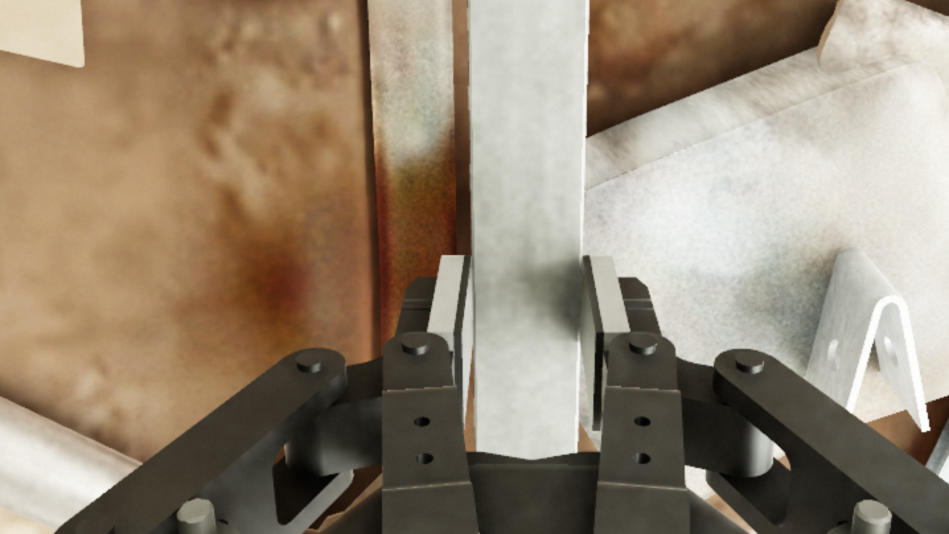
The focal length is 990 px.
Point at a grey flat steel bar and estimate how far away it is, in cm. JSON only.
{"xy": [517, 97], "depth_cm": 20.5}
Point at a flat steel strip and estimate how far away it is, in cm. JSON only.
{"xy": [398, 91], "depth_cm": 29.2}
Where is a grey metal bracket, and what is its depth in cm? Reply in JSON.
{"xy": [861, 284], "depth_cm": 25.4}
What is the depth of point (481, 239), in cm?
21.6
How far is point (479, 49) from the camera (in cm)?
20.1
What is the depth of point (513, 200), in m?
0.213
